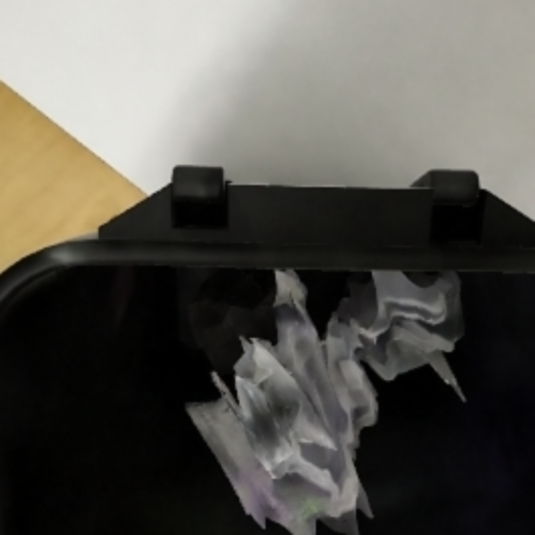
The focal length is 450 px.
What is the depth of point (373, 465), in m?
0.209
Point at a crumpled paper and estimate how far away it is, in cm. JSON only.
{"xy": [266, 459], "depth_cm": 15.2}
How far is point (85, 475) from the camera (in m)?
0.177
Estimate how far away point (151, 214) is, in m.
0.113
